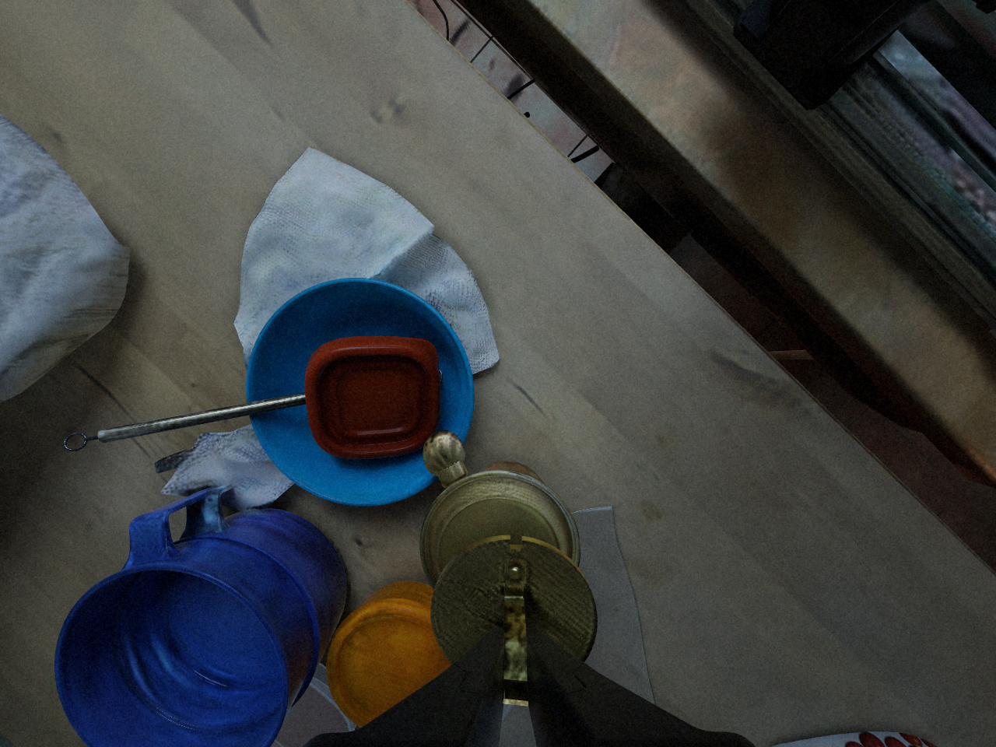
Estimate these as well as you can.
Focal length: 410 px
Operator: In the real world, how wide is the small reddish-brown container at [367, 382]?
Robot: Approximately 6.6 cm.
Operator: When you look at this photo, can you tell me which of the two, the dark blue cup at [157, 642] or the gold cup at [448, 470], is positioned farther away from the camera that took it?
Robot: Farther: the dark blue cup
